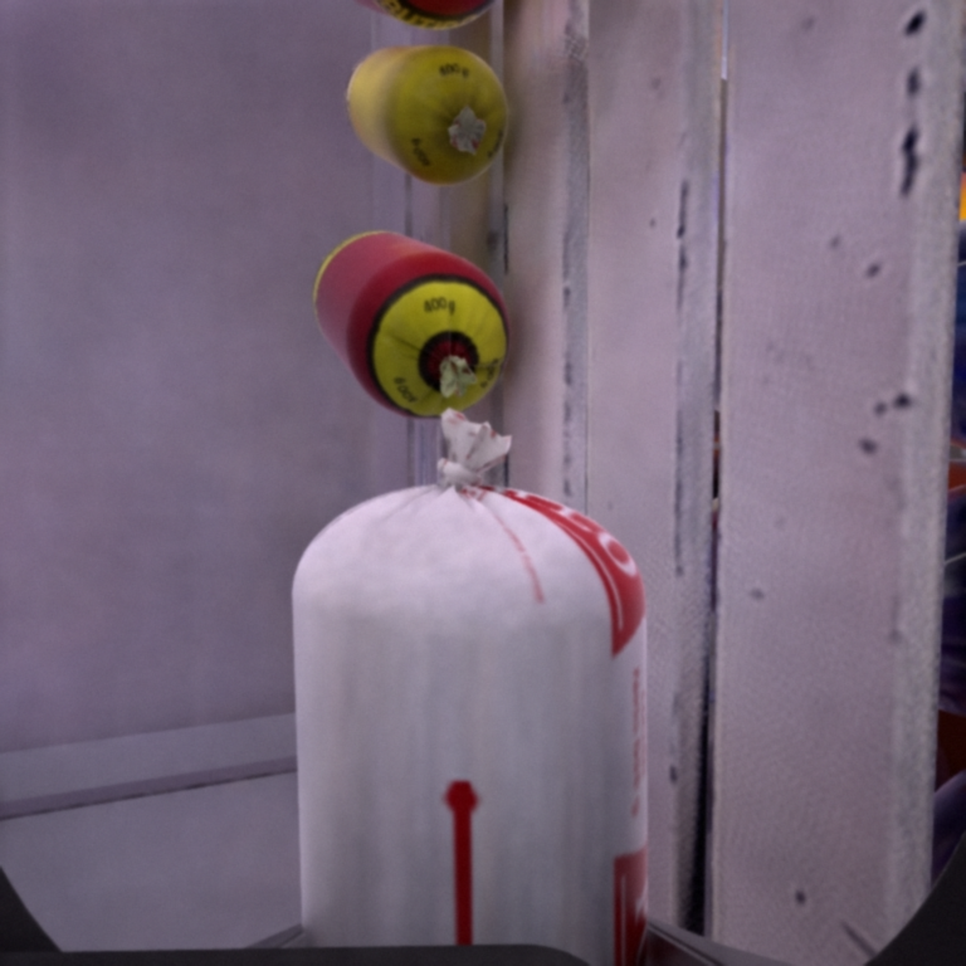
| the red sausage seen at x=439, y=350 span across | 0.060 metres |
